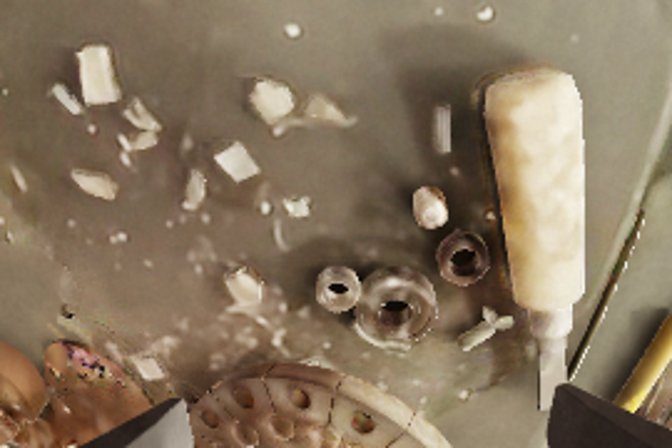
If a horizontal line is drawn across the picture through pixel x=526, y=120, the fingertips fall below it.
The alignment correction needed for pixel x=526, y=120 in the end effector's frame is 48 mm to the right and 48 mm up.
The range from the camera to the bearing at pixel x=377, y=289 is 207 mm.
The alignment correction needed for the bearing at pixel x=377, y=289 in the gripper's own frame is 4 mm to the right and 20 mm down.
